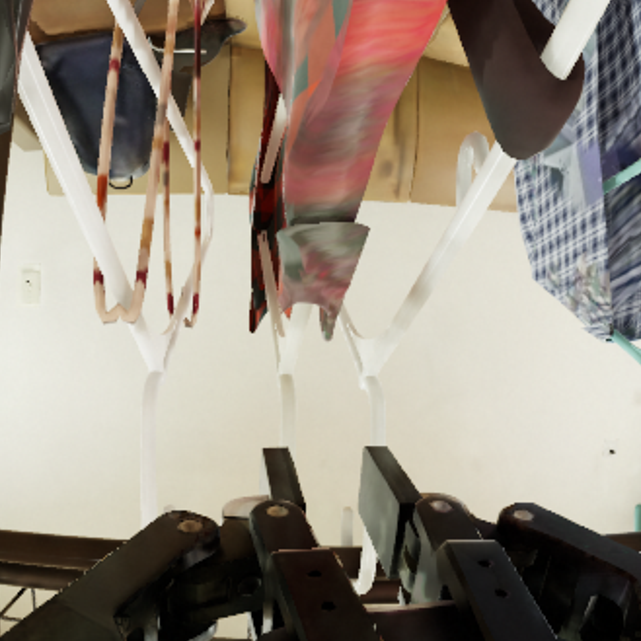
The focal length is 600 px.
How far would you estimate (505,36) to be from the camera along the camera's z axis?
11.6 centimetres

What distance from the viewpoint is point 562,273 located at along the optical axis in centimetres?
43.2

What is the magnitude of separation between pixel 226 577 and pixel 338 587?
32mm

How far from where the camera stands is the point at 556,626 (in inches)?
4.62

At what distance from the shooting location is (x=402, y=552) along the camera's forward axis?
0.136 m

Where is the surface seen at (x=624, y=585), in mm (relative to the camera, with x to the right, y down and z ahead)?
(62, 50, 101)

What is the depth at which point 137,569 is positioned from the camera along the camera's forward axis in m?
0.095

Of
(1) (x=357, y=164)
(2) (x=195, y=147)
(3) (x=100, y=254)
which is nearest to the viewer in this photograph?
(1) (x=357, y=164)

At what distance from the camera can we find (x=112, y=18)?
141.5 cm

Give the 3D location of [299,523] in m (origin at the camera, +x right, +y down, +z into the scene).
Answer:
(-0.004, 0.041, 0.117)

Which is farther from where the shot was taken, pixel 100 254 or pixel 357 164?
pixel 100 254

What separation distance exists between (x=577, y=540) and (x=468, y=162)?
0.102 m

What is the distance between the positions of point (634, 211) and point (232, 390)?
1.698 metres

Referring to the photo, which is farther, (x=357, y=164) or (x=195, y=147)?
(x=195, y=147)

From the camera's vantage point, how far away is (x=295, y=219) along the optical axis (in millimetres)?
150

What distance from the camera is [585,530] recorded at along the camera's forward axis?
0.118 meters

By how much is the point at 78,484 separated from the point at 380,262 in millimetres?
1285

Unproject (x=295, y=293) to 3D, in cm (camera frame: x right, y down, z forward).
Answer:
(-0.7, -0.8, 17.6)

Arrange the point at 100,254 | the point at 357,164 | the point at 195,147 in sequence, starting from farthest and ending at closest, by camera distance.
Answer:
the point at 195,147
the point at 100,254
the point at 357,164

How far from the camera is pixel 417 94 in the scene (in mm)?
1807

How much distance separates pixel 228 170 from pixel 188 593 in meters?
1.803

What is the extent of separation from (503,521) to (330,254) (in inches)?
3.19
